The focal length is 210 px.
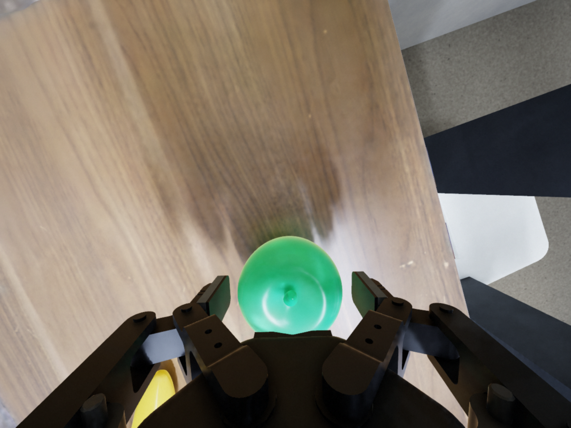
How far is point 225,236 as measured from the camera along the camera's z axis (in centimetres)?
18.6

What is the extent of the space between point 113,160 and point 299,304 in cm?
19.5

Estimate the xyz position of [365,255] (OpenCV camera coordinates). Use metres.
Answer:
(0.073, 0.038, 0.187)

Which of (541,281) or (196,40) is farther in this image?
(541,281)

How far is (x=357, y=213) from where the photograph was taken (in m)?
0.18

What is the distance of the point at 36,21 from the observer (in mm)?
165

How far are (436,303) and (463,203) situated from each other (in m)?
0.78

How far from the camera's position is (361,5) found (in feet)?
0.53

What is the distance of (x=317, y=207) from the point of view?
0.18 m

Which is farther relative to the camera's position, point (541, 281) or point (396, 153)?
point (541, 281)

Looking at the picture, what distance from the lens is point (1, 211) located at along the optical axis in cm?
18.5

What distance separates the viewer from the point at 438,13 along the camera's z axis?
0.76 meters

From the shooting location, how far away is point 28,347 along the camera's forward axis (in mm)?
201

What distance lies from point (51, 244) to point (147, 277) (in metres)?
0.09

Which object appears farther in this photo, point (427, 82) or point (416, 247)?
point (427, 82)

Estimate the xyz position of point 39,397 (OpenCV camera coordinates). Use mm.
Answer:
(-250, 186, 208)

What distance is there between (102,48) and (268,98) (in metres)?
0.14
